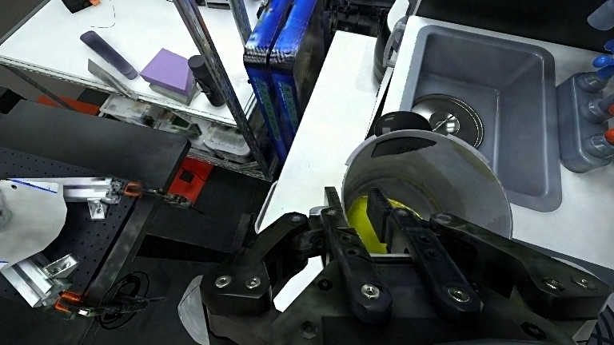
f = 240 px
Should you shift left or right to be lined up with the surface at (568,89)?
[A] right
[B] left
[A] right
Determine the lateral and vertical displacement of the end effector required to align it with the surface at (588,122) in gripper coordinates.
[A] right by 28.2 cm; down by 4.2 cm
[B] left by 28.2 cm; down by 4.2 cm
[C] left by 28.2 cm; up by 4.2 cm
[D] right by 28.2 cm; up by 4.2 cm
[D] right by 28.2 cm; up by 4.2 cm
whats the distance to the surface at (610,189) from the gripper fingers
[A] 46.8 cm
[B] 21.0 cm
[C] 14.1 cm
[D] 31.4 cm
[D] 31.4 cm
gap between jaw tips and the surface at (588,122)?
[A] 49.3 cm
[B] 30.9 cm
[B] 30.9 cm
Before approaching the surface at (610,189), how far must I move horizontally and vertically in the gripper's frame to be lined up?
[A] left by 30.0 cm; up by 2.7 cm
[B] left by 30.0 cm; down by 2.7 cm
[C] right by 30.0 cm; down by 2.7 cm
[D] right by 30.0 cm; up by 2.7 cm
[C] right by 30.0 cm; down by 2.7 cm
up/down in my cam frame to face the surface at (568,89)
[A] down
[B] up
[B] up
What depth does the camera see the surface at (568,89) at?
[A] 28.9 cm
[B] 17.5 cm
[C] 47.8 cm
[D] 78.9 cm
[A] 28.9 cm
